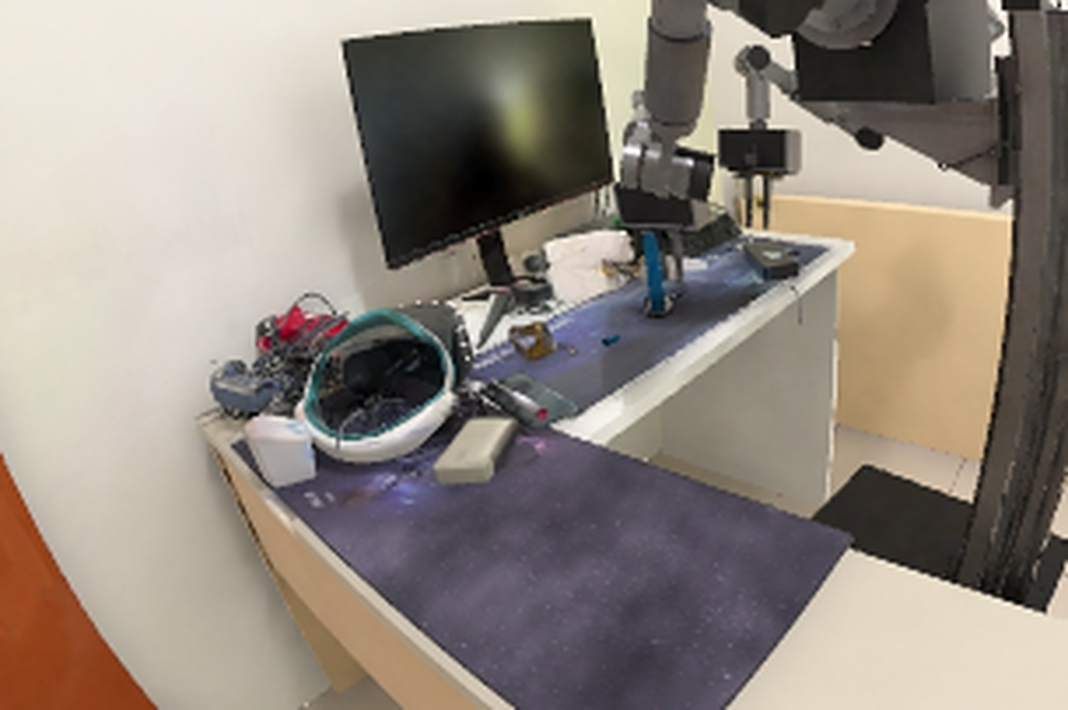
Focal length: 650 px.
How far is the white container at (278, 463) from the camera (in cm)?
82.2
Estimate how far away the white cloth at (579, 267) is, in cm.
137.7
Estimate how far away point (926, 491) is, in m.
1.121
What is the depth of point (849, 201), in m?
1.699
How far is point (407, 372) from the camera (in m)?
1.010
